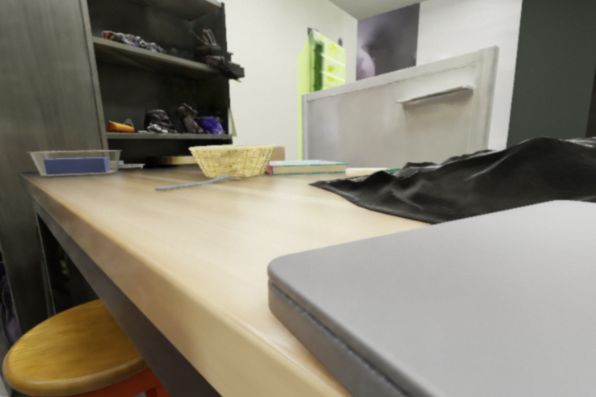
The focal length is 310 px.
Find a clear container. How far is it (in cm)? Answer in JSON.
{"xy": [104, 160], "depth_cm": 76.5}
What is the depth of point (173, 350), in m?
0.193
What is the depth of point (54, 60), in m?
1.130
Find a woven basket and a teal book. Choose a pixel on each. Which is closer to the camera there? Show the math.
Woven basket: at (227, 156), depth ≈ 56.0 cm
Teal book: at (283, 169), depth ≈ 64.0 cm
Depths: 56.0 < 64.0
Answer: woven basket
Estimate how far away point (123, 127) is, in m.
1.363
